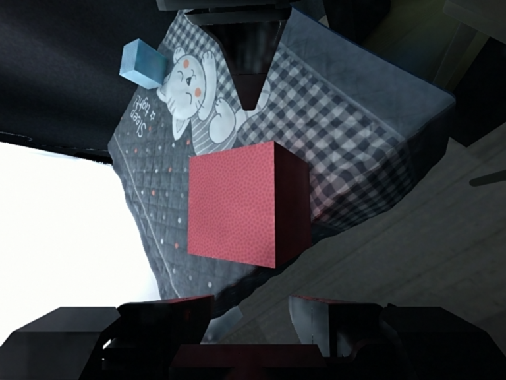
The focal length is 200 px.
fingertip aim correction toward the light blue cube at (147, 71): Left by 0.21 m, then up by 0.34 m.
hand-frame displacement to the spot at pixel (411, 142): Right by 0.17 m, then up by 0.14 m, then forward by 0.03 m.
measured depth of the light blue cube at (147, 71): 0.39 m.
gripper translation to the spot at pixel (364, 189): Right by 0.13 m, then up by 0.10 m, then forward by 0.06 m.
